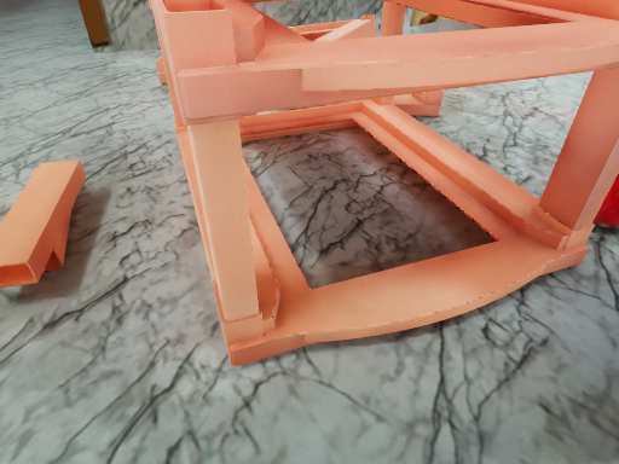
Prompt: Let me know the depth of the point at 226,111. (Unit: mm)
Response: roughly 155 mm

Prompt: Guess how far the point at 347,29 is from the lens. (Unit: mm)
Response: roughly 698 mm

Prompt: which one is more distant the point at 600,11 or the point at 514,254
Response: the point at 514,254

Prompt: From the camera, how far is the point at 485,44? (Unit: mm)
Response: roughly 179 mm

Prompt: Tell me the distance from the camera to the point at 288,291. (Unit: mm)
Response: roughly 275 mm

